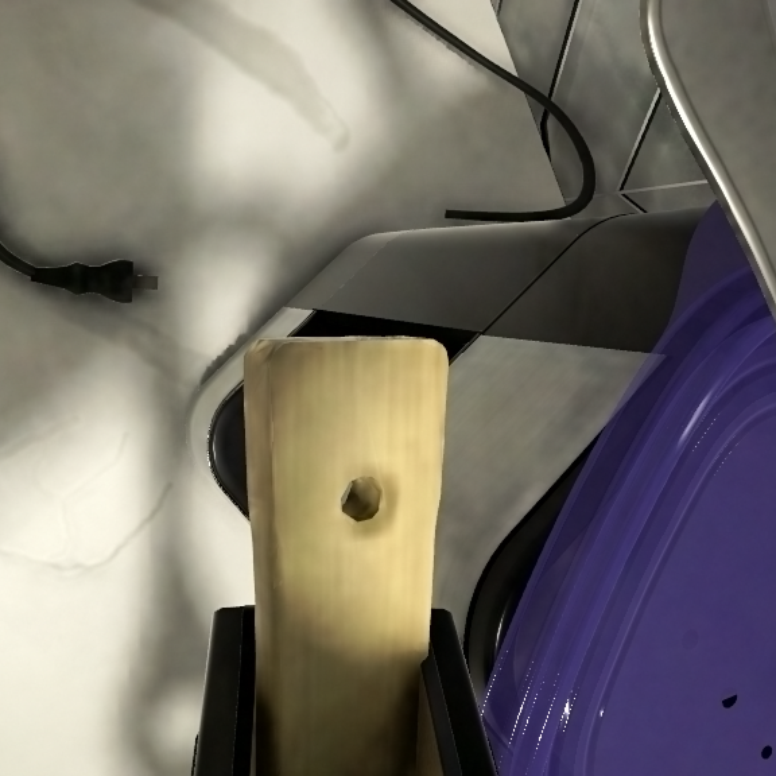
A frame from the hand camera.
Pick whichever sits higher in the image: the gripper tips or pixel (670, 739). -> the gripper tips
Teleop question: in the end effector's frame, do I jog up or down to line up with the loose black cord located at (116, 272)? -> down
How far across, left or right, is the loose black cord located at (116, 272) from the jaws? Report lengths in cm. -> 8.1 cm to the left
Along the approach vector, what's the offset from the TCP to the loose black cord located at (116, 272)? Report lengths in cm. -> about 24.5 cm
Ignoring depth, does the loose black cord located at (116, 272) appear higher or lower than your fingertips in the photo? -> higher
